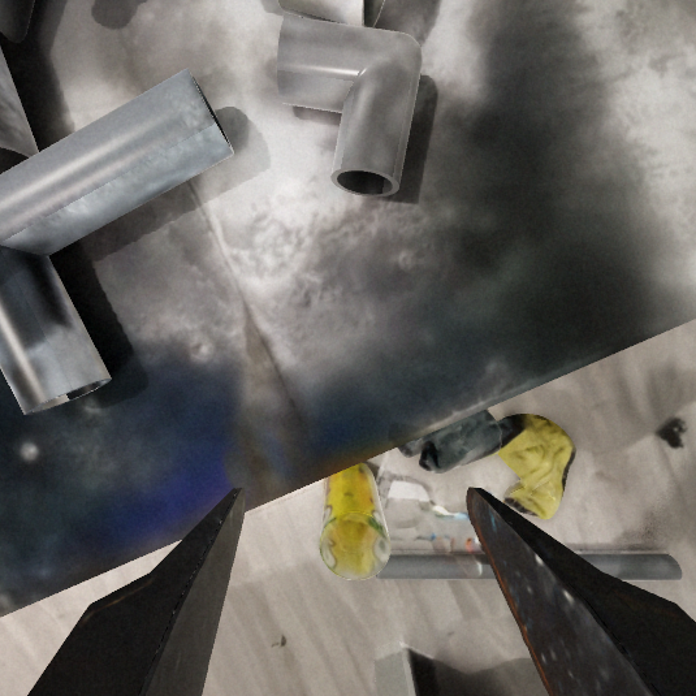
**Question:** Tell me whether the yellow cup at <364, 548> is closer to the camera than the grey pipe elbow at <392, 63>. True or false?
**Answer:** false

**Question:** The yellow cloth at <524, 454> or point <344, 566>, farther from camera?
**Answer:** the yellow cloth at <524, 454>

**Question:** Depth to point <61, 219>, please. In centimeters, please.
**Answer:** 12.3cm

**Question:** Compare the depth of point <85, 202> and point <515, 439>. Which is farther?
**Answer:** point <515, 439>

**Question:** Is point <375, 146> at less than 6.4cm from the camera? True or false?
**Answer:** false

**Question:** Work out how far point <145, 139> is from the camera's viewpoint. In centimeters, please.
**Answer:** 11.7cm

